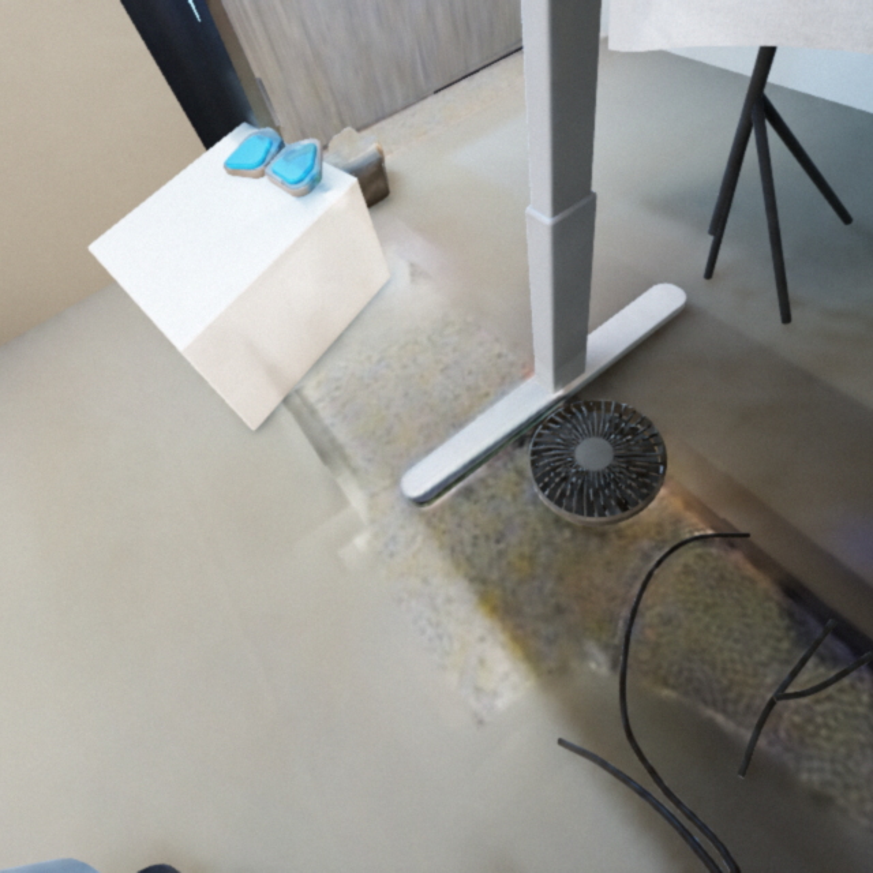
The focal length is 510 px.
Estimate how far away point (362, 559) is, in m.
0.859
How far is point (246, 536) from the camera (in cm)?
92.6
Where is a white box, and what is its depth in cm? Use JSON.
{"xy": [266, 303], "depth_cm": 95.5}
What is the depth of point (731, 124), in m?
1.293
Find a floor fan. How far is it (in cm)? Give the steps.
Position in the image: (606, 465)
Opposite edges: (528, 463), (667, 463)
Size in the image = 667 - 528 = 139 px
Real size ≈ 20.7 cm
Depth = focal length * real size / size in the image = 510 * 20.7 / 139 = 75.9 cm
